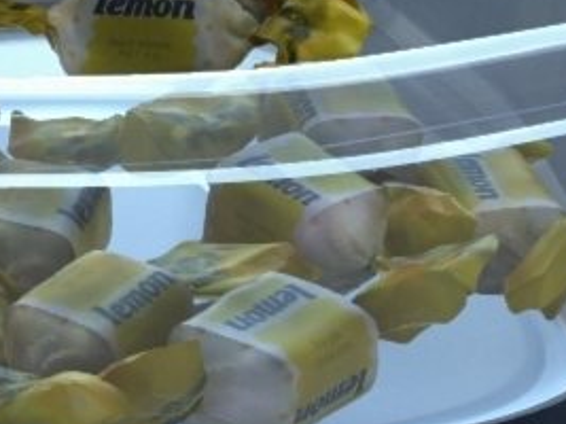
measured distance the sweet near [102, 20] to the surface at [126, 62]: 0.6 centimeters
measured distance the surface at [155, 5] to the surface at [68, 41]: 1.2 centimeters
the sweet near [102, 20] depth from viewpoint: 47.0 centimeters
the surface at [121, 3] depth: 47.0 centimeters
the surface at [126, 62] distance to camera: 47.1 centimeters
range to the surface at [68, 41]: 47.2 centimeters
